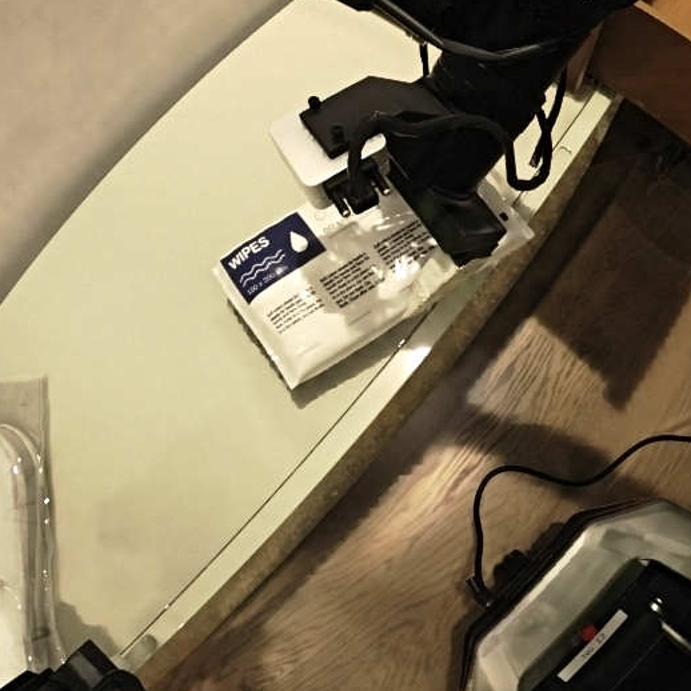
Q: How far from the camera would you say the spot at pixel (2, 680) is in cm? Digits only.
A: 30.5
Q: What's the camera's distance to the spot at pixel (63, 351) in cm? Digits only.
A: 39.3
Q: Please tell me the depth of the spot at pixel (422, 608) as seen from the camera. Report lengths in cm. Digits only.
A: 82.3
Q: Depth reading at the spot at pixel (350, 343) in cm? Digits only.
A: 30.9
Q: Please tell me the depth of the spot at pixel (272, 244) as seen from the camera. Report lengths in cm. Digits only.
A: 31.6
